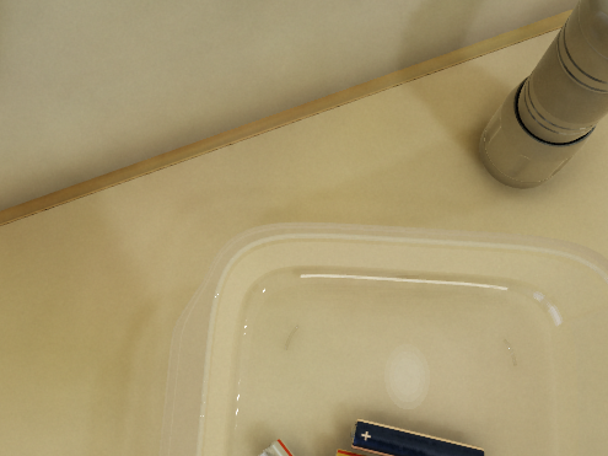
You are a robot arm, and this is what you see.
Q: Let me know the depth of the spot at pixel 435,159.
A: 27.0 centimeters.
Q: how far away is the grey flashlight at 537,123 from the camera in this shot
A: 22.1 centimeters.
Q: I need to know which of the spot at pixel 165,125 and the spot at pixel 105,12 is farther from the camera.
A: The spot at pixel 165,125.
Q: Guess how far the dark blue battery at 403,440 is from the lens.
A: 23.3 centimeters.
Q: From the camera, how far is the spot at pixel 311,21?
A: 21.7 centimeters.
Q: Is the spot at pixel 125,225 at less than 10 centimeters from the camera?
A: No.
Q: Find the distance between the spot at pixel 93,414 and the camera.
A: 24.9 centimeters.
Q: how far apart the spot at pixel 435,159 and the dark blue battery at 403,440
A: 10.6 centimeters.
